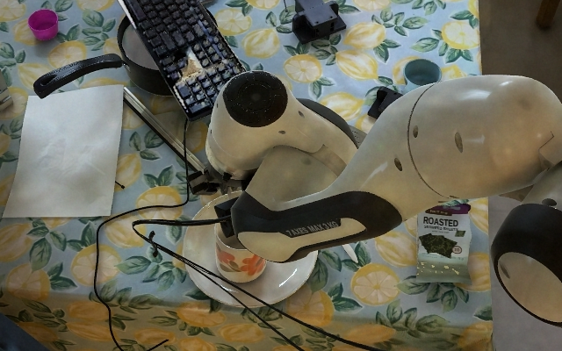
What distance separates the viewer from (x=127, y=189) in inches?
59.79

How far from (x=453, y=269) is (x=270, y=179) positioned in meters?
0.53

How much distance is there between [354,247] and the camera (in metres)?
1.46

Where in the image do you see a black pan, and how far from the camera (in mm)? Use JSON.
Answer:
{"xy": [145, 79], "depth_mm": 1594}

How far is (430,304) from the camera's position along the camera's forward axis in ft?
4.58

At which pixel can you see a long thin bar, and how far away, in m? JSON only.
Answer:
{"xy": [172, 127], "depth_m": 1.577}

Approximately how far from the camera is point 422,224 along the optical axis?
1439 mm

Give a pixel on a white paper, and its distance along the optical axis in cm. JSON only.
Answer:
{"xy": [56, 185], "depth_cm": 151.9}

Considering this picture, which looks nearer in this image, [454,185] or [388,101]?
[454,185]

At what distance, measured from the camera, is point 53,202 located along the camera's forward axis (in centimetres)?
150.1

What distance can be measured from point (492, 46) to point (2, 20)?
1.56 metres

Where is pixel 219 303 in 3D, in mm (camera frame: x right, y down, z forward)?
(-98, 203, 1397)

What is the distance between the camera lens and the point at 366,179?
32.24 inches

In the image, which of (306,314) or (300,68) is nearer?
(306,314)

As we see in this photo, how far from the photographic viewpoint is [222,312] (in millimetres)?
1402

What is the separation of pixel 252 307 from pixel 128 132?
429 millimetres

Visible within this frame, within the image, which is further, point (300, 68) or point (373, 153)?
point (300, 68)

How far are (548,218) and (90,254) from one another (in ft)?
3.12

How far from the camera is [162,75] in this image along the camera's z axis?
5.091ft

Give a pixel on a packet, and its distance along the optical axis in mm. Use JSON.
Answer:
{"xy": [453, 229], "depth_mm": 1432}

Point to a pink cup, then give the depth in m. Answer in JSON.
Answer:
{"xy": [43, 22], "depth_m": 1.734}

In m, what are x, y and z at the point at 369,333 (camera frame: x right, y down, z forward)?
(0.142, 0.255, 1.414)
